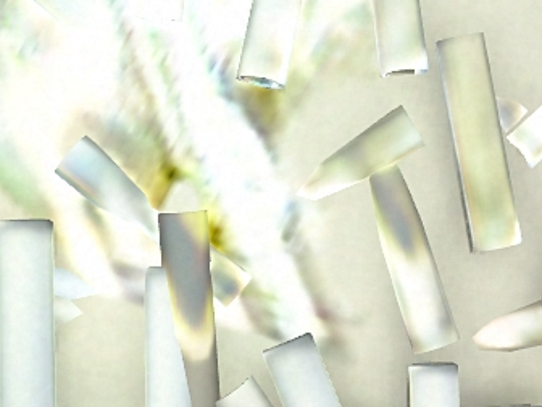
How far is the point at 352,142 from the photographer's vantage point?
190mm

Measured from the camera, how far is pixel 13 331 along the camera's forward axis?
0.608ft

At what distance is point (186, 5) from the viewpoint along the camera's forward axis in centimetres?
18.8

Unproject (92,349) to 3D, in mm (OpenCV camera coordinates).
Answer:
(-25, 21, 188)

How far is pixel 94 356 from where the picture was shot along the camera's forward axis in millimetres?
188

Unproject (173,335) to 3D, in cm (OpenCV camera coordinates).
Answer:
(-1.4, 1.9, 18.6)

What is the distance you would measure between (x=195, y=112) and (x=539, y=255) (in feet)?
0.190

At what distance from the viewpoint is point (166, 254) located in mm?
186

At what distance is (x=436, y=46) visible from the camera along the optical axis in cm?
19.1

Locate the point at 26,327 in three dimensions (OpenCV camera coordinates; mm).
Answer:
(-34, 17, 185)

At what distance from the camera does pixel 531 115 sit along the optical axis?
19.5 cm

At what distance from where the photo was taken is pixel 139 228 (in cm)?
18.8

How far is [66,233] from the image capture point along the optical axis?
0.190 metres
